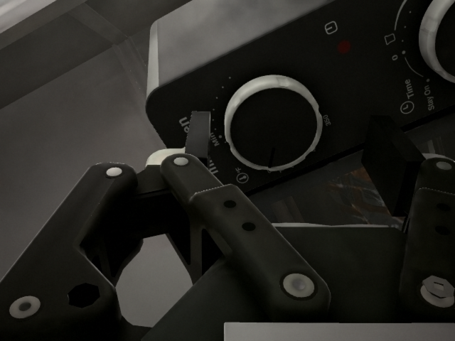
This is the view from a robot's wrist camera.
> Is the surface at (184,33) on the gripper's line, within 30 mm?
no
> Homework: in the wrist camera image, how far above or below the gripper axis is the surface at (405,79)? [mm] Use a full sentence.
For the arm to point straight at the surface at (405,79), its up/down shift in the gripper's own frame is 12 mm up.
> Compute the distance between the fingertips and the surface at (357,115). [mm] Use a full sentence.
The distance from the fingertips to the surface at (357,115) is 45 mm.
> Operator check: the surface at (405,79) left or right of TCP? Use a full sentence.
To reach the surface at (405,79), the hand has to go right.
